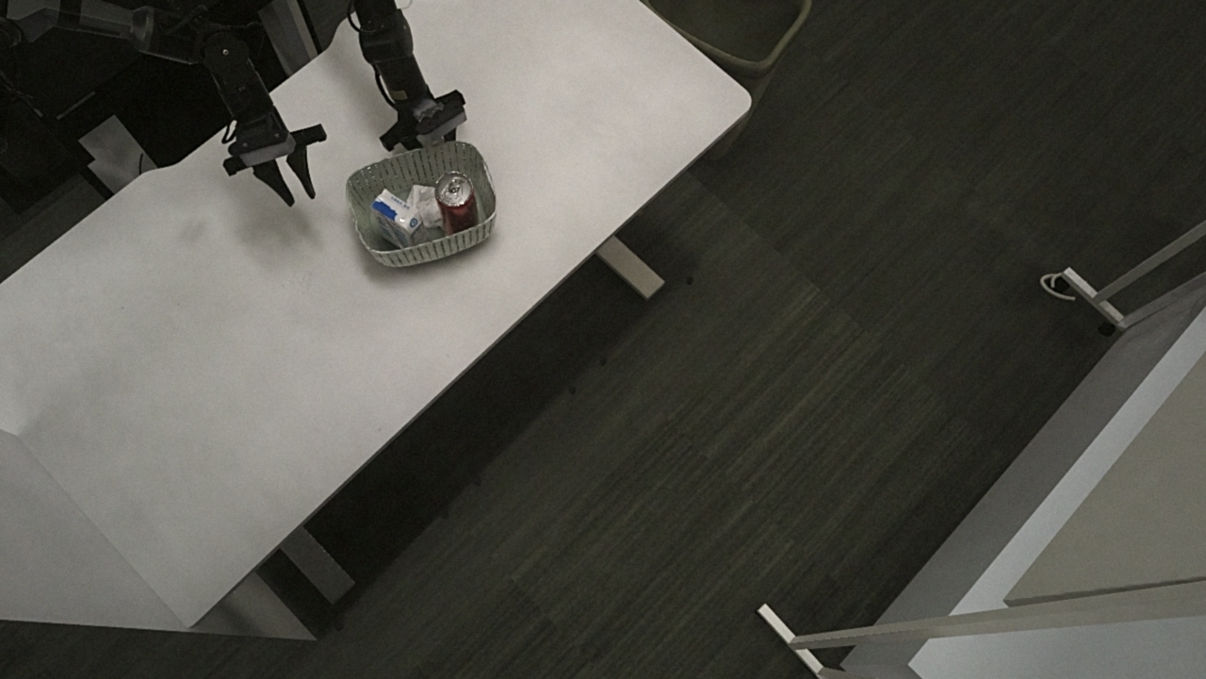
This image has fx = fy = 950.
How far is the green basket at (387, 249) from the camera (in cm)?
142.2
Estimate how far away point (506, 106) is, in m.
1.574
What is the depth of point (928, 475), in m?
2.176
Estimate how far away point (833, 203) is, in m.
2.384
